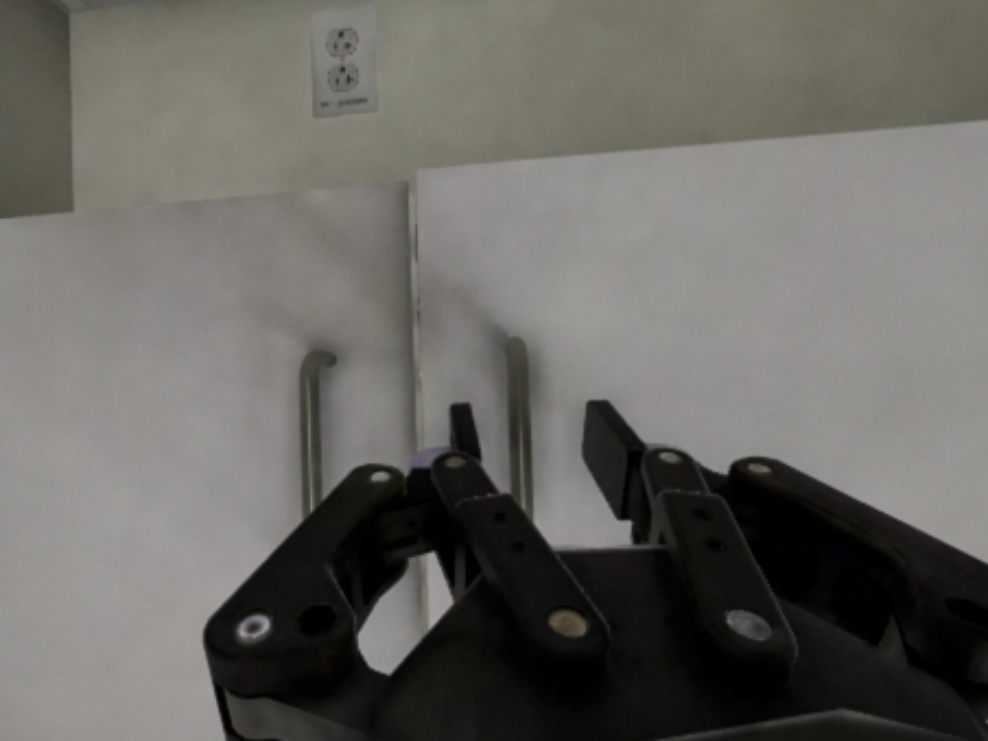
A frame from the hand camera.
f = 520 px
(1) How far off are the gripper fingertips from the surface at 254,492?
Solution: roughly 0.130 m
(2) Give me the side offset to the surface at 634,278, measured from the fingertips.
Solution: 0.048 m to the right
(3) Need to align with the surface at 234,237: what's my horizontal and vertical correction?
Solution: 0.121 m to the left, 0.054 m up
(4) find the forward offset of the surface at 634,278 from the fingertips along the tool axis
Solution: roughly 0.047 m
(5) Up or down, in the image from the gripper's camera, to point the fingers at the surface at 634,278?
Solution: up
(6) How far does the hand need to go straight ahead to be even with the surface at 234,237?
Solution: roughly 0.087 m
